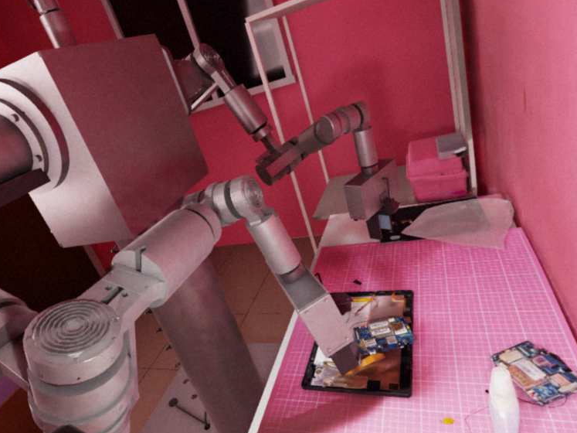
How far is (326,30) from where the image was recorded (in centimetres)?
206.7

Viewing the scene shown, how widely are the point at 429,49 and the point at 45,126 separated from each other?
196.0cm

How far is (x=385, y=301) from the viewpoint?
763 mm

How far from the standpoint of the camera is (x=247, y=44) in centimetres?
219.5

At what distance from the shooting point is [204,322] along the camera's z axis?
78.9 cm

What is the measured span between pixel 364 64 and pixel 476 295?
168.5cm

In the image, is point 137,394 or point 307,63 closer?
point 137,394

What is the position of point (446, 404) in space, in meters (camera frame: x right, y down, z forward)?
(0.217, 0.261, 0.549)

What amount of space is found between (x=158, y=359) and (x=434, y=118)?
77.18 inches

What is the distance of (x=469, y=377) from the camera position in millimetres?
577

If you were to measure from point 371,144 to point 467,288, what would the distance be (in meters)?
0.340

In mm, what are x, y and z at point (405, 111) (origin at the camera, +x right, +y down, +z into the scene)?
(637, -577, 2164)

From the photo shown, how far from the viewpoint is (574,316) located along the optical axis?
0.618 metres

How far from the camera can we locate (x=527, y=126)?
0.742 metres

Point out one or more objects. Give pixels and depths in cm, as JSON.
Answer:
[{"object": "translucent plastic bag", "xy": [489, 229], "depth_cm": 83.8}, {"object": "blue circuit board", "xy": [563, 383], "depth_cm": 52.9}, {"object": "open tablet", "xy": [378, 369], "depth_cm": 62.5}]

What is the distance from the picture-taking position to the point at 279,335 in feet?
6.215

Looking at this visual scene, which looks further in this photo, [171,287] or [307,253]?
[307,253]
